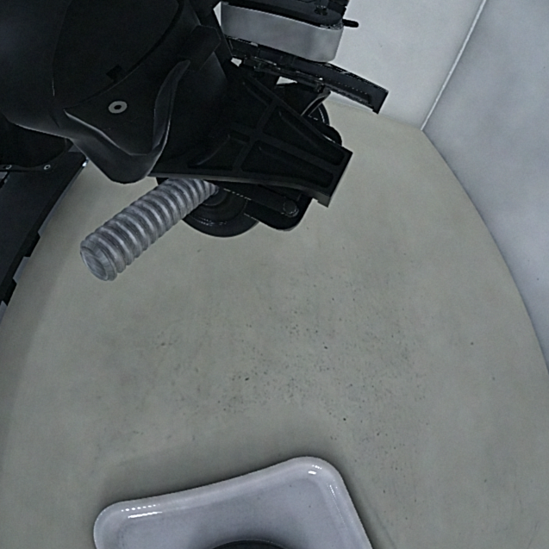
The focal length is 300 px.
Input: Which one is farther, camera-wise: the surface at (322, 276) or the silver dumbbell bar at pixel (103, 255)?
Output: the surface at (322, 276)
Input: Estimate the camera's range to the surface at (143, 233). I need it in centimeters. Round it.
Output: approximately 14 cm
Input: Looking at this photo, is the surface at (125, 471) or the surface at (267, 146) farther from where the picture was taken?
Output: the surface at (125, 471)
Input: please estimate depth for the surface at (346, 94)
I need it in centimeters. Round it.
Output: approximately 20 cm
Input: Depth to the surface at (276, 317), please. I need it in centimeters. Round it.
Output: approximately 29 cm
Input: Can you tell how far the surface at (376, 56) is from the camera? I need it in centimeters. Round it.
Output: approximately 57 cm
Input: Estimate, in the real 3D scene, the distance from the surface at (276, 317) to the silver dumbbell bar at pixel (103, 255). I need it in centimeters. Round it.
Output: approximately 19 cm
